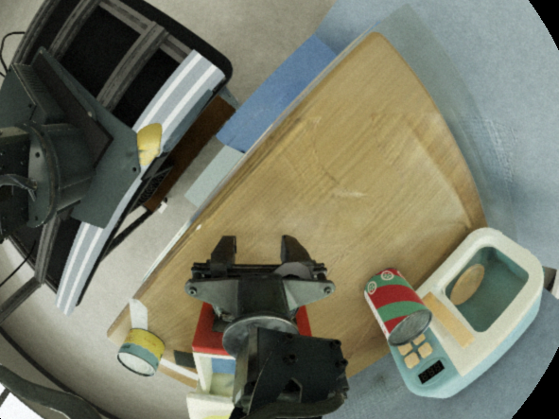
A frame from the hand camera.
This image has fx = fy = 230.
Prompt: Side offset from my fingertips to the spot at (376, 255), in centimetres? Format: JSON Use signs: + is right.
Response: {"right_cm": 14.0}

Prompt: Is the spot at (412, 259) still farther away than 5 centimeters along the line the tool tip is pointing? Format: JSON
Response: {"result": false}

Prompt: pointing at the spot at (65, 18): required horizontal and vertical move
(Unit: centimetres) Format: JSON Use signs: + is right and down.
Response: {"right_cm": -28.8, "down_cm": -30.3}

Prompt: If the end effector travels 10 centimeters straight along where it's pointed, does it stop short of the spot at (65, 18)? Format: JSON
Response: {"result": false}

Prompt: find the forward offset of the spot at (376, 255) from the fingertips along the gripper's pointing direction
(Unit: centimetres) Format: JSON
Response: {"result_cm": 2.8}

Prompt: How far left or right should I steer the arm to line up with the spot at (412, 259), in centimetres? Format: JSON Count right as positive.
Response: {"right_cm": 20.0}

